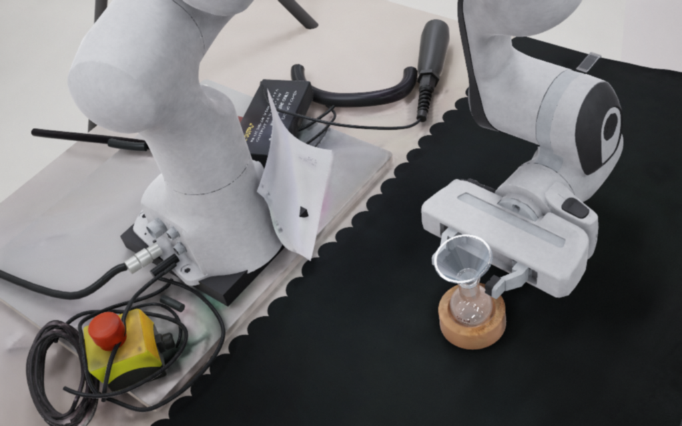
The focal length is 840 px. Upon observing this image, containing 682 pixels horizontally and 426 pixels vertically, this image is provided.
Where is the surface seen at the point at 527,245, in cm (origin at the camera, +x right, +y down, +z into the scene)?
(20.9, 3.6, 94.0)

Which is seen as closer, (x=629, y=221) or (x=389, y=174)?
(x=629, y=221)

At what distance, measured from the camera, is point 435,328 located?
1026mm

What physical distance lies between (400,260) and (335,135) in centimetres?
26.4

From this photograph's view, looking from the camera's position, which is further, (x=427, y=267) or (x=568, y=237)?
(x=427, y=267)

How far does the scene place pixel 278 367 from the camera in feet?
3.36

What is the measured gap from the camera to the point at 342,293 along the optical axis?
1.09 metres

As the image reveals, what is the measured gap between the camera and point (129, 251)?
118.4 cm

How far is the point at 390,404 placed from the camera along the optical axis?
0.96 metres

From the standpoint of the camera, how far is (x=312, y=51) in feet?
4.80

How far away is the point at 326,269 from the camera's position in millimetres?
1118

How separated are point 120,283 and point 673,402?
710mm

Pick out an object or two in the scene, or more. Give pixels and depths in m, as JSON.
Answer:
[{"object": "handheld switch", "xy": [433, 50], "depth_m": 1.336}, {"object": "clear round bottom flask", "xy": [471, 310], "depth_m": 0.971}, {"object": "clear funnel", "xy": [460, 251], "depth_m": 0.947}]

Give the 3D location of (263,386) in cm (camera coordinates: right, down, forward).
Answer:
(-9.3, 20.9, 101.0)

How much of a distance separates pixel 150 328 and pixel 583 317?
1.721 ft

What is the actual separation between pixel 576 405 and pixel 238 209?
0.46 metres

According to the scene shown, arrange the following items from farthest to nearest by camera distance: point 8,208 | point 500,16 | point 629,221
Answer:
point 8,208
point 629,221
point 500,16

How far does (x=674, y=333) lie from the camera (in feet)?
3.17
